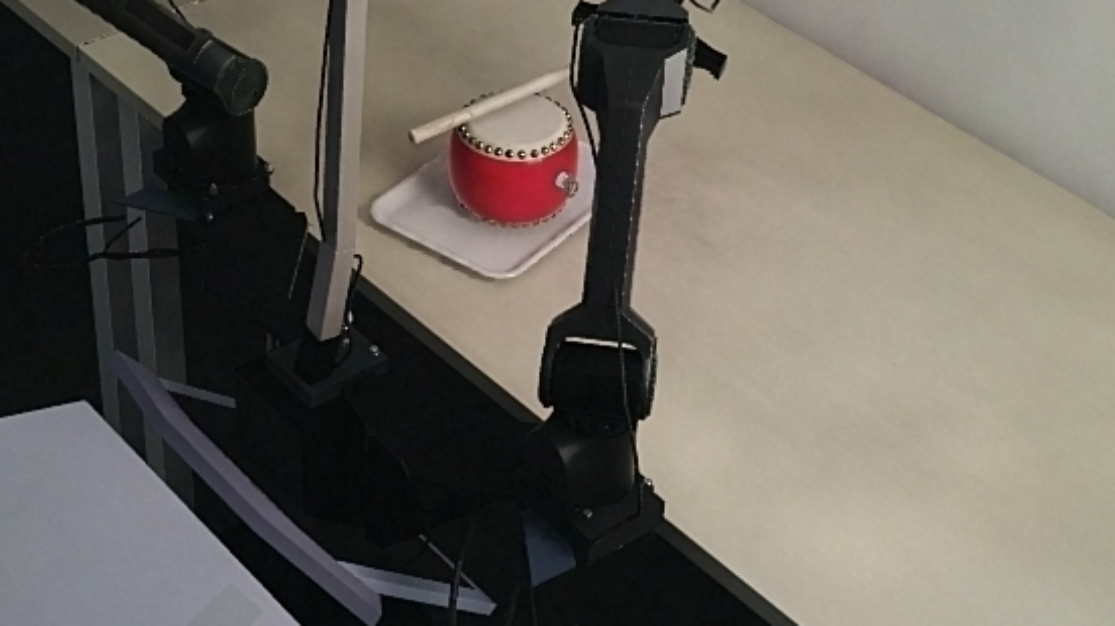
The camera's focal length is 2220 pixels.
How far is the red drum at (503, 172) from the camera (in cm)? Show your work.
True size: about 14.1 cm
Opposite edges: (454, 193), (577, 141)
Apparent size = sqrt((577 - 454)^2 + (193 - 141)^2) = 134 px
Depth = focal length * true size / apparent size = 2220 * 14.1 / 134 = 233.6 cm
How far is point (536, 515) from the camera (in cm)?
198.0
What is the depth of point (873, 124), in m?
2.54
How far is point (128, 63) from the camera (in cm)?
262.9
